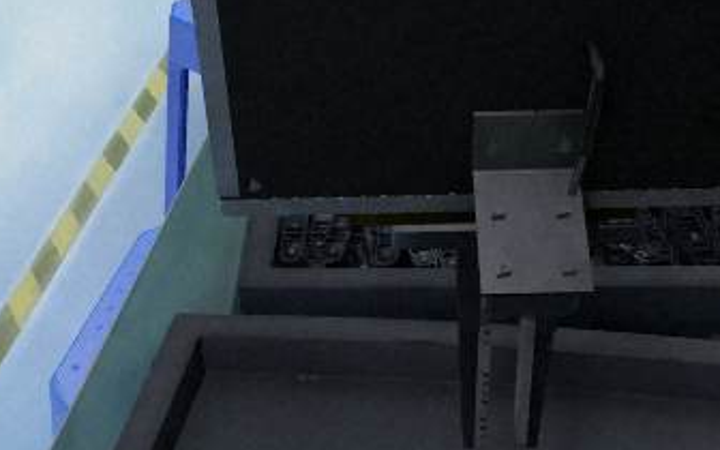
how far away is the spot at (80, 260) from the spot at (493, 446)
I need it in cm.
146.9 centimeters
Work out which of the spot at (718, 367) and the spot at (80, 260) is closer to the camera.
the spot at (718, 367)
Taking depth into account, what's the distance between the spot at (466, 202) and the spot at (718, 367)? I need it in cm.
21.8 centimeters
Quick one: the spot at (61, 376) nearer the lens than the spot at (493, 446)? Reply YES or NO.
NO
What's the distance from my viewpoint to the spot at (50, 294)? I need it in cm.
176.1 centimeters
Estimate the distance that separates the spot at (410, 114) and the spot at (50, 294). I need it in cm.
157.7 centimeters
